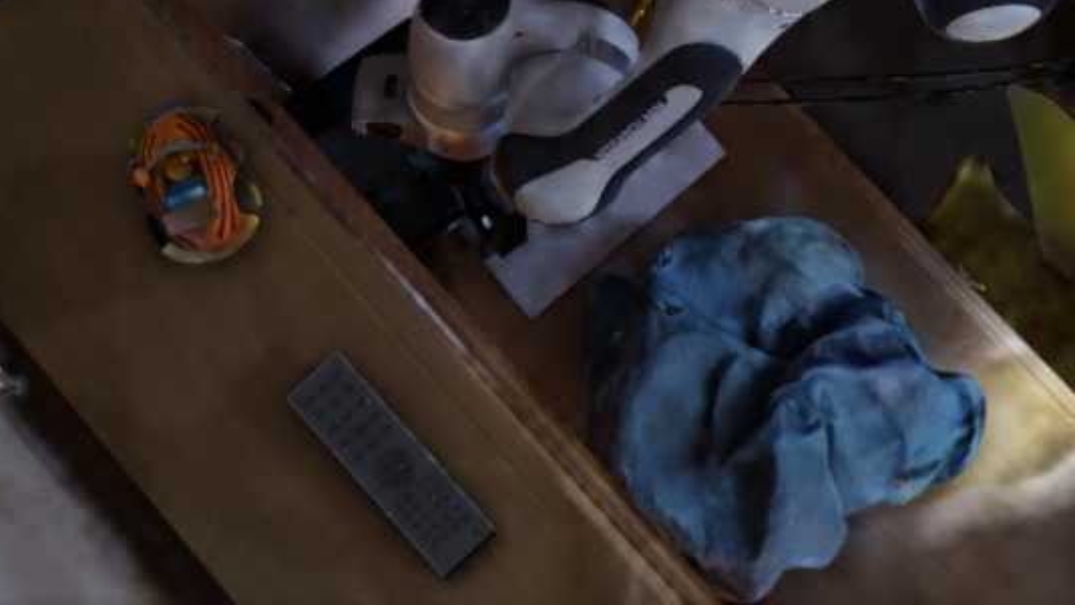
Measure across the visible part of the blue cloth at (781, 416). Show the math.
Actual size ≈ 26.4 cm
Endpoints: (650, 267), (863, 509)
Size in the image = sqrt((863 - 650)^2 + (509 - 267)^2) = 322 px
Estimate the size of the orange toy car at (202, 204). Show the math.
Actual size ≈ 12.0 cm
Endpoints: (167, 110), (221, 256)
Size in the image = sqrt((221 - 167)^2 + (256 - 110)^2) = 156 px
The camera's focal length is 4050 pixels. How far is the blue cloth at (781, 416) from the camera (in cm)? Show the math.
Depth = focal length * actual size / size in the image = 4050 * 26.4 / 322 = 332.0 cm
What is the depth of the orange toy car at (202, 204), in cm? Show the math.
Depth = focal length * actual size / size in the image = 4050 * 12.0 / 156 = 311.5 cm
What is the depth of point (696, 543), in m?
3.218
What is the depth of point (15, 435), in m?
2.984
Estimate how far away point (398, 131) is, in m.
3.238
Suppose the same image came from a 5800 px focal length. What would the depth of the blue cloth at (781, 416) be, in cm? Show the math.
Depth = focal length * actual size / size in the image = 5800 * 26.4 / 322 = 475.5 cm
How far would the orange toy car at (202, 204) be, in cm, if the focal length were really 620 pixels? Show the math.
Depth = focal length * actual size / size in the image = 620 * 12.0 / 156 = 47.7 cm
